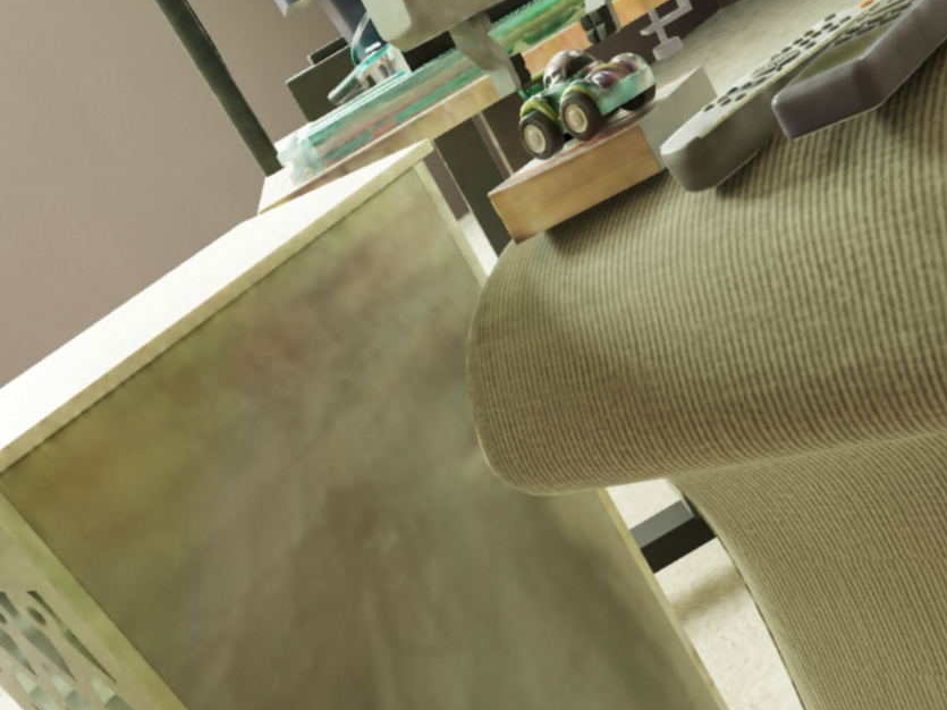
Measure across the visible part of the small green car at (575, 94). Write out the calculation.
Real size ≈ 8.4 cm
Edge pixels: (519, 130), (638, 56)
Size in pixels = √((638 - 519)² + (130 - 56)²) = 140 px
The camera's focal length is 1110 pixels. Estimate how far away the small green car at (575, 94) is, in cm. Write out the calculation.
Distance from the camera = focal length · real size / size in pixels = 1110 · 8.4 / 140 = 66.6 cm
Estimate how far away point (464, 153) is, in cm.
227.2
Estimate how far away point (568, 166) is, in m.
0.641
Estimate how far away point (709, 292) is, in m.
0.576
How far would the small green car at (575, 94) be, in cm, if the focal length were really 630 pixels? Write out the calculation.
Distance from the camera = focal length · real size / size in pixels = 630 · 8.4 / 140 = 37.8 cm
